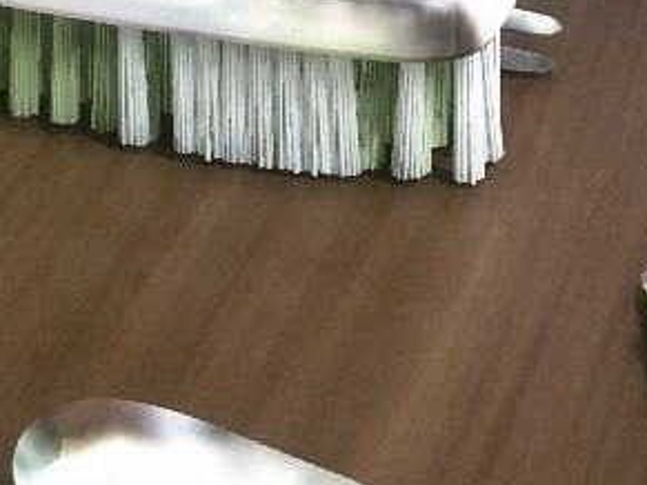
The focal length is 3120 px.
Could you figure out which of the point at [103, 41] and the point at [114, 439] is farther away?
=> The point at [103, 41].
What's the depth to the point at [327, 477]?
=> 35.7 cm.
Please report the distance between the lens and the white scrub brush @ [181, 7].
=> 44.2 cm.
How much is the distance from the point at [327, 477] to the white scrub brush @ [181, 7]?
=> 10.6 cm.
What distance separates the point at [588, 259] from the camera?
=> 42.9 cm.
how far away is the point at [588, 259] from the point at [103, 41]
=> 8.0 cm.
